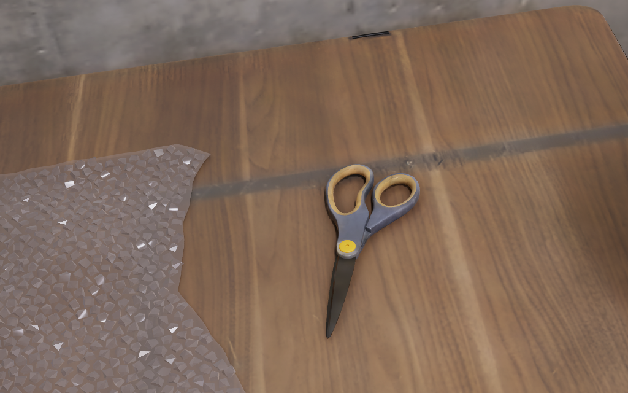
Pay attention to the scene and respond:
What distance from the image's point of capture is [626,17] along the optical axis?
1.192 meters

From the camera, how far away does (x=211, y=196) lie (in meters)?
0.996

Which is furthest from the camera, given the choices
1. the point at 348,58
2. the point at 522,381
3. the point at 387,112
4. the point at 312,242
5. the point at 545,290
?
the point at 348,58

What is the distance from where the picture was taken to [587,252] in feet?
2.932

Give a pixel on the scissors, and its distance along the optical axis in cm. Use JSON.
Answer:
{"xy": [351, 225], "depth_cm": 93.0}

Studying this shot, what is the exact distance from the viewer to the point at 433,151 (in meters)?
1.011

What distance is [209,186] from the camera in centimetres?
100.7

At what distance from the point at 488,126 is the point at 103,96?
402 mm

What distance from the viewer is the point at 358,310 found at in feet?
2.857

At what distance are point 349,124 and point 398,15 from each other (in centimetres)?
17.3

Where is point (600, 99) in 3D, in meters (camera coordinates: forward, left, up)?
(1.045, -0.277, 0.094)

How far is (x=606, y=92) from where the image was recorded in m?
1.052

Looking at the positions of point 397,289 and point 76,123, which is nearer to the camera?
point 397,289

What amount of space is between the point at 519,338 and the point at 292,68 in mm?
430

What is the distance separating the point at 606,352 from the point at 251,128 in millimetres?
421

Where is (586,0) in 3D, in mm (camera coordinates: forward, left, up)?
(1173, -296, 212)

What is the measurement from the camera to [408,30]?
1.170m

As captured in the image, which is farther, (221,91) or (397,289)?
(221,91)
